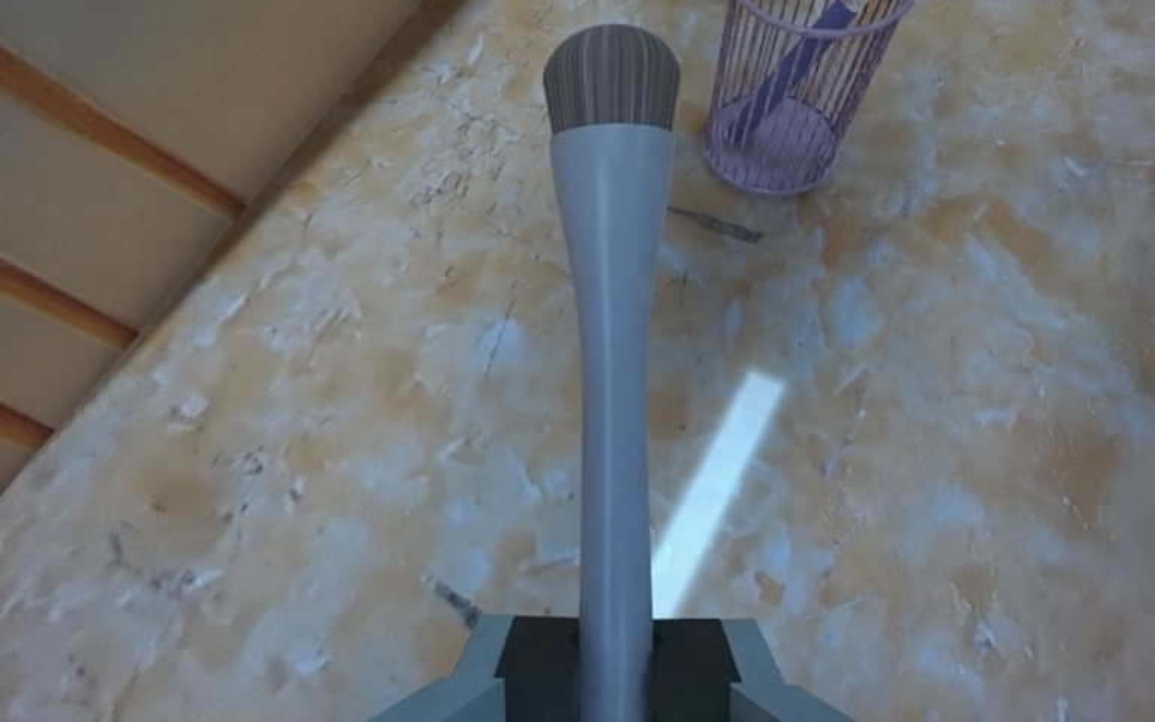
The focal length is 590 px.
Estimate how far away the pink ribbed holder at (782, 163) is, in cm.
30.3
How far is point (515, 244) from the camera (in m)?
0.32
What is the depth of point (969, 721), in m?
0.22
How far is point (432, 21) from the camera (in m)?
0.40
